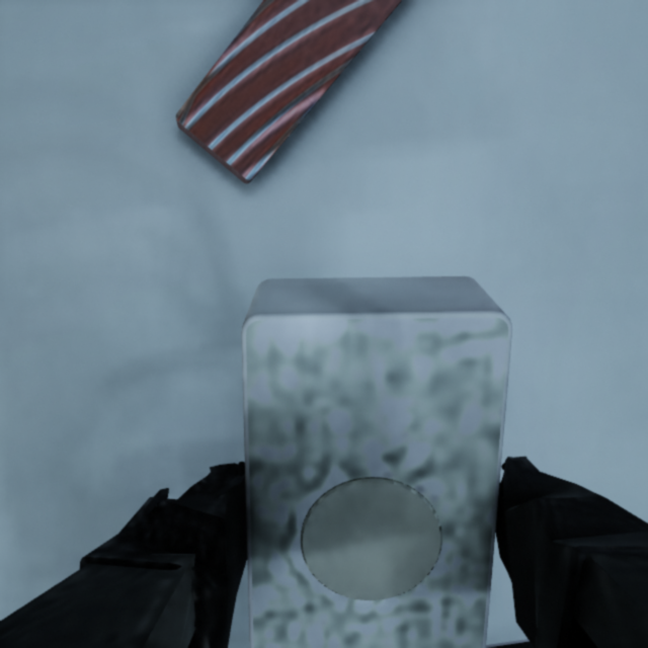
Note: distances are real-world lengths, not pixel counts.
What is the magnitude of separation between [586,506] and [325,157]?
12.2 centimetres

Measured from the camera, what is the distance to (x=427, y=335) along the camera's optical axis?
89 mm

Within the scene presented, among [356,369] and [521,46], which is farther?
[521,46]

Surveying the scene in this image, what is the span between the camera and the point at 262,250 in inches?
7.42

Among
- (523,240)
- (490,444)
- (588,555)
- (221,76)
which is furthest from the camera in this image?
(523,240)

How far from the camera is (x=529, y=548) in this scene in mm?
87

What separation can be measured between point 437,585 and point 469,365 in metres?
0.035

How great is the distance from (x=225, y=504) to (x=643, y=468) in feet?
0.545

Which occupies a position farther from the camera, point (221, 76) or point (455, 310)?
point (221, 76)

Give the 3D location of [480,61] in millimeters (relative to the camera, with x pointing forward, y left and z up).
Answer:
(172, -40, 67)

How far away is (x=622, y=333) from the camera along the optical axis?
19.5cm

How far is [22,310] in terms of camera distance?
19.5 cm

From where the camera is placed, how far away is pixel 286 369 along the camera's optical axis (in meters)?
0.090

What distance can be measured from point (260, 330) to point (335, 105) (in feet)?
0.346

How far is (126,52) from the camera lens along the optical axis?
17.3 cm

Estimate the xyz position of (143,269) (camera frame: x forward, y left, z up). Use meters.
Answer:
(0.191, 0.051, 0.015)

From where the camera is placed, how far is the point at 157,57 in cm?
17.3

